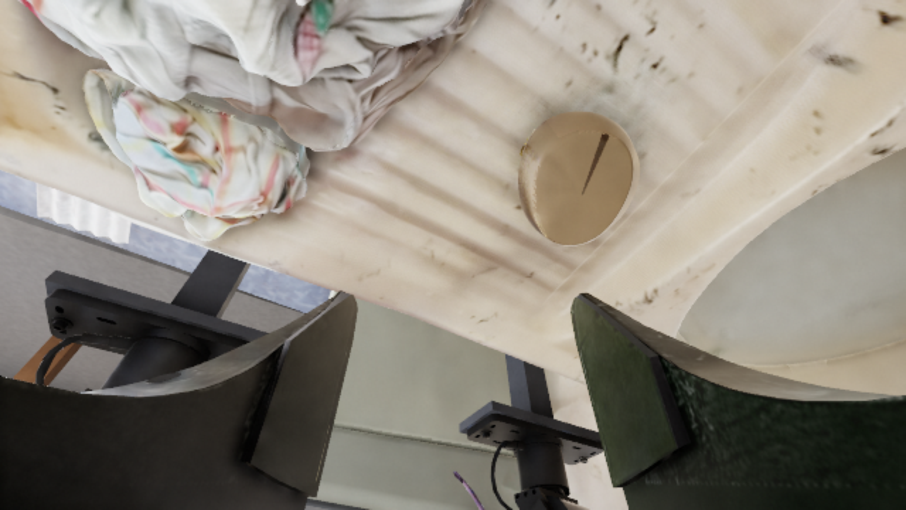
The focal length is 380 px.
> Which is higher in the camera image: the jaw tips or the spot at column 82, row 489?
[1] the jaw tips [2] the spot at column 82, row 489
1
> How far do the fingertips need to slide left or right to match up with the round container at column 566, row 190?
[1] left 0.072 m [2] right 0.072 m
2
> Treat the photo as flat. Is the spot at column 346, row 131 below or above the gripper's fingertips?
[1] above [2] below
1
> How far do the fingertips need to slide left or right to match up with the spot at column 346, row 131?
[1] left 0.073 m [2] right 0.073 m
1
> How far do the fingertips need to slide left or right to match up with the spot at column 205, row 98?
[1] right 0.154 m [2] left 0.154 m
2
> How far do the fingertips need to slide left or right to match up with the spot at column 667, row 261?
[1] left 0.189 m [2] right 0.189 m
2
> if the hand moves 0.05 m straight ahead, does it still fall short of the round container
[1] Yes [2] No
1
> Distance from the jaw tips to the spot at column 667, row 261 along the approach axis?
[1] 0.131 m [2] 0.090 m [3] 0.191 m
1
